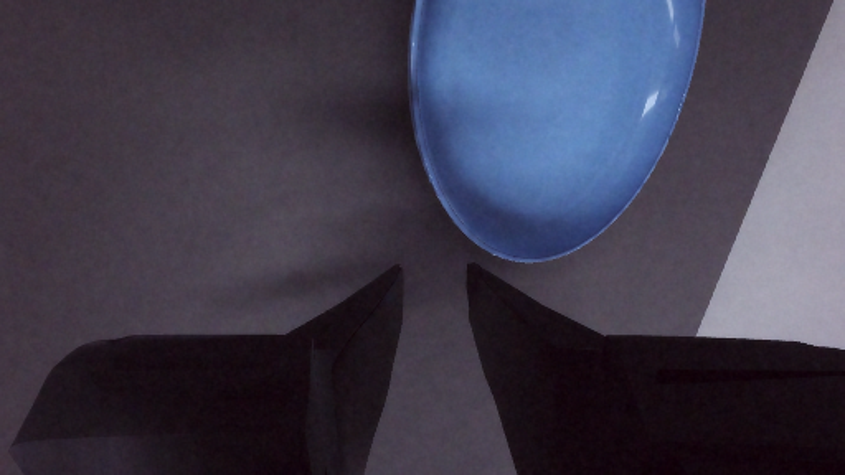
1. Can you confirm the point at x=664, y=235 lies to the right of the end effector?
yes
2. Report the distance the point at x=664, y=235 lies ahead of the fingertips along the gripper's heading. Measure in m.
0.196 m
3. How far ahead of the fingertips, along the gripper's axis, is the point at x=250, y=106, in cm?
2.6 cm
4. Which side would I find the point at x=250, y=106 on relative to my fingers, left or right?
left
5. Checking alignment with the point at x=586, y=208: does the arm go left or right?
right
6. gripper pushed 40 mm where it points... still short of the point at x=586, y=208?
yes
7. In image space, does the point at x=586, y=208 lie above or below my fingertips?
above
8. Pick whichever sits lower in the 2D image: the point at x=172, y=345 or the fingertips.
the point at x=172, y=345
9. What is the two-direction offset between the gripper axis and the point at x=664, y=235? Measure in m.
0.240 m right, then 0.059 m down
